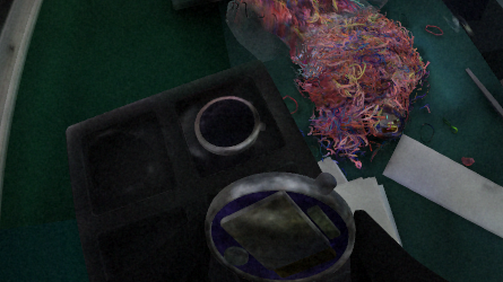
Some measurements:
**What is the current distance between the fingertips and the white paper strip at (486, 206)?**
My estimate: 354 mm.

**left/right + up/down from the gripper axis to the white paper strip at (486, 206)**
Move 224 mm right and 185 mm down.

